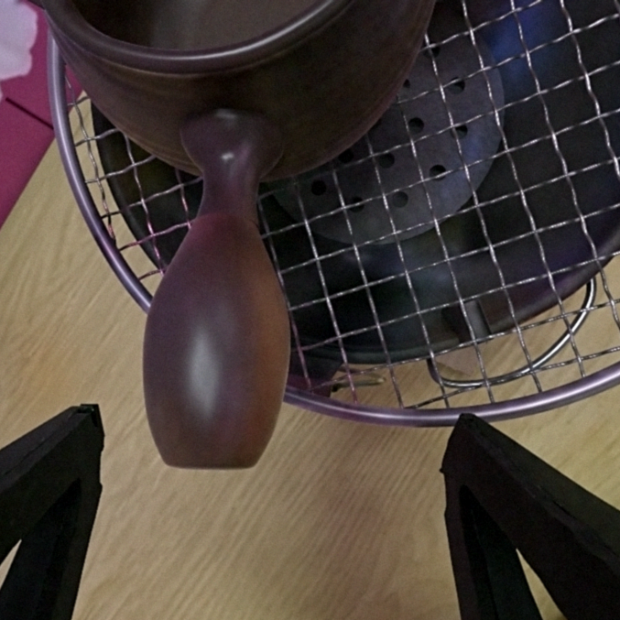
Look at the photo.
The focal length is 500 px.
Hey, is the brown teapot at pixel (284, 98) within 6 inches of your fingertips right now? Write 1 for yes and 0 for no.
1
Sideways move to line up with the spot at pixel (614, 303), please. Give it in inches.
4.1 inches right
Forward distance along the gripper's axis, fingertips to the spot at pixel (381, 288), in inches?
approx. 5.5 inches
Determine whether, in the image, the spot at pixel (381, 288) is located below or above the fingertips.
above
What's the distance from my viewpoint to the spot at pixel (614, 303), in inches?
approx. 6.1 inches
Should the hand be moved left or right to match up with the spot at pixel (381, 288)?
right
